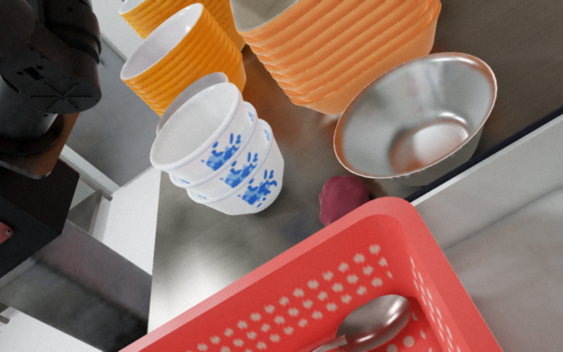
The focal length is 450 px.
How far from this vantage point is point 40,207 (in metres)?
0.73

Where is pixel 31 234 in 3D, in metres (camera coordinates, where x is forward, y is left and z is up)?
(0.727, 0.406, -0.094)

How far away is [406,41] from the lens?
0.42 meters

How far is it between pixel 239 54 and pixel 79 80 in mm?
254

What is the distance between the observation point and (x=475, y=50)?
448 millimetres

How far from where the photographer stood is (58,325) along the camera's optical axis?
88.7 cm

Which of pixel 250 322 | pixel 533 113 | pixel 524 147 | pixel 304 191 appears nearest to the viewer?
pixel 524 147

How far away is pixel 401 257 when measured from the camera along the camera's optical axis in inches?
11.69

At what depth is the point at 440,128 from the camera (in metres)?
0.41

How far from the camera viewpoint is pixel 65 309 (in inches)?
33.98

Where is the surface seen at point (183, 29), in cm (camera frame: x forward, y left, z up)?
(69.0, 15.1, 22.4)

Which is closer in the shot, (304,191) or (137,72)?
(304,191)

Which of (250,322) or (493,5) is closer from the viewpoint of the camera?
(250,322)

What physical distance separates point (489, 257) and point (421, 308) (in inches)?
2.25

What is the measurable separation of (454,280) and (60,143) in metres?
0.65

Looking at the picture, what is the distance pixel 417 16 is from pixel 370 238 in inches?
9.02

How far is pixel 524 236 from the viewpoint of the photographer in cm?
29.7

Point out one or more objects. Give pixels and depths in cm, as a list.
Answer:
- steel spoon (352, 336): 31.4 cm
- rice bowls (203, 133): 49.5 cm
- steel bowl (422, 104): 41.9 cm
